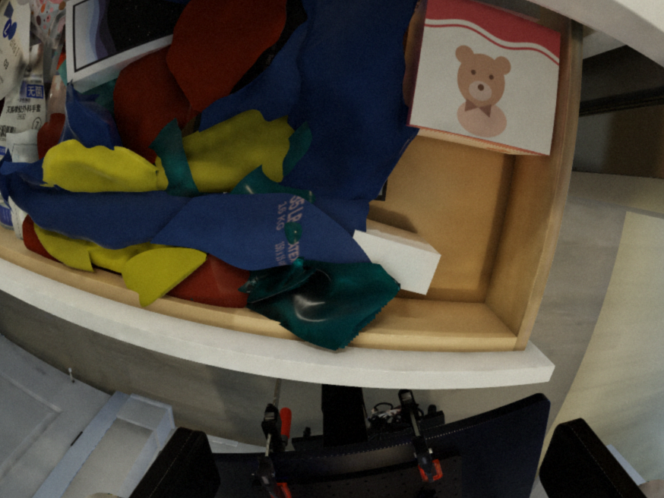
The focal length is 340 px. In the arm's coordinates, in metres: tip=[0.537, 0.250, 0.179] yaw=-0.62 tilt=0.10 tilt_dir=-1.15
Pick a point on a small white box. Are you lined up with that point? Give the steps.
Small white box: pixel (394, 242)
Spot straight below the gripper: (349, 251)
Offset right in the picture ≈ 0.036 m
Offset up in the picture ≈ 0.006 m
Picture right, in the arm's axes = (cos(yaw), sin(yaw)) = (cos(-0.62), sin(-0.62)) = (0.814, -0.581)
Picture up, in the arm's axes = (-sin(yaw), cos(yaw)) = (0.581, 0.814)
Move = offset right × picture right + offset up × picture up = 0.036 × (0.814, -0.581) + 0.006 × (0.581, 0.814) = (0.033, -0.016) m
New position = tip + move = (0.537, 0.250) + (0.033, -0.016) = (0.570, 0.234) m
Length of the move = √(0.033² + (-0.016)²) = 0.037 m
Lined up (within 0.02 m)? 0.037 ≥ 0.02, so no
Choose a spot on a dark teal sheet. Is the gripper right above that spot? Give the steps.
Dark teal sheet: pixel (343, 309)
Spot straight below the gripper: (349, 251)
Offset right in the picture ≈ -0.006 m
Offset up in the picture ≈ -0.047 m
Picture right, in the arm's axes = (cos(yaw), sin(yaw)) = (cos(-0.62), sin(-0.62)) = (0.814, -0.581)
Picture up, in the arm's axes = (-sin(yaw), cos(yaw)) = (0.581, 0.814)
Move = offset right × picture right + offset up × picture up = -0.006 × (0.814, -0.581) + (-0.047) × (0.581, 0.814) = (-0.032, -0.035) m
New position = tip + move = (0.537, 0.250) + (-0.032, -0.035) = (0.505, 0.215) m
Length of the move = √((-0.032)² + (-0.035)²) = 0.047 m
Lined up (within 0.02 m)? 0.047 ≥ 0.02, so no
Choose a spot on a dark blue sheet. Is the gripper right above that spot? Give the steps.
Dark blue sheet: pixel (364, 12)
Spot straight below the gripper: (349, 251)
Offset right in the picture ≈ 0.013 m
Offset up in the picture ≈ 0.190 m
Picture right, in the arm's axes = (cos(yaw), sin(yaw)) = (cos(-0.62), sin(-0.62)) = (0.814, -0.581)
Picture up, in the arm's axes = (-sin(yaw), cos(yaw)) = (0.581, 0.814)
Move = offset right × picture right + offset up × picture up = 0.013 × (0.814, -0.581) + 0.190 × (0.581, 0.814) = (0.121, 0.147) m
New position = tip + move = (0.537, 0.250) + (0.121, 0.147) = (0.658, 0.397) m
Length of the move = √(0.121² + 0.147²) = 0.190 m
Lined up (within 0.02 m)? 0.190 ≥ 0.02, so no
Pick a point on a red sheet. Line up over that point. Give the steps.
Red sheet: pixel (207, 33)
Spot straight below the gripper: (349, 251)
Offset right in the picture ≈ -0.115 m
Offset up in the picture ≈ 0.177 m
Picture right, in the arm's axes = (cos(yaw), sin(yaw)) = (cos(-0.62), sin(-0.62)) = (0.814, -0.581)
Picture up, in the arm's axes = (-sin(yaw), cos(yaw)) = (0.581, 0.814)
Move = offset right × picture right + offset up × picture up = -0.115 × (0.814, -0.581) + 0.177 × (0.581, 0.814) = (0.009, 0.211) m
New position = tip + move = (0.537, 0.250) + (0.009, 0.211) = (0.546, 0.461) m
Length of the move = √(0.009² + 0.211²) = 0.211 m
Lined up before moving (within 0.02 m)? 0.211 ≥ 0.02, so no
